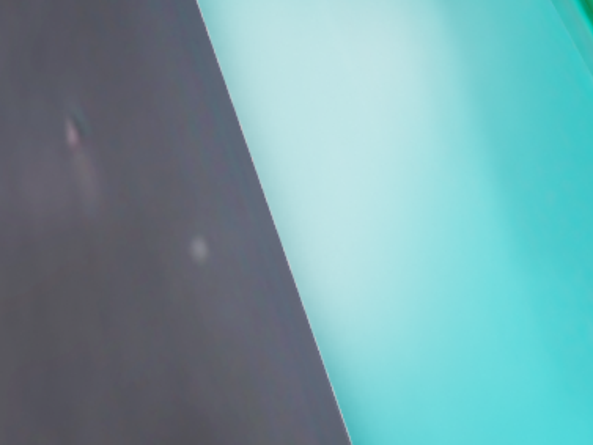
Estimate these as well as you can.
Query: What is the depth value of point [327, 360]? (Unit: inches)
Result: 7.5 inches
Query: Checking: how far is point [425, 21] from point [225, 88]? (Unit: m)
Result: 0.050 meters
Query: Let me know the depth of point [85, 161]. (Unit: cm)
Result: 19.8 centimeters
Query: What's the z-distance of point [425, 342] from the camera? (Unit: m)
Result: 0.191 meters
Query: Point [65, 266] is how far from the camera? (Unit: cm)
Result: 19.1 centimeters
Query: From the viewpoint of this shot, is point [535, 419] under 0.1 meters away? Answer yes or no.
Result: no
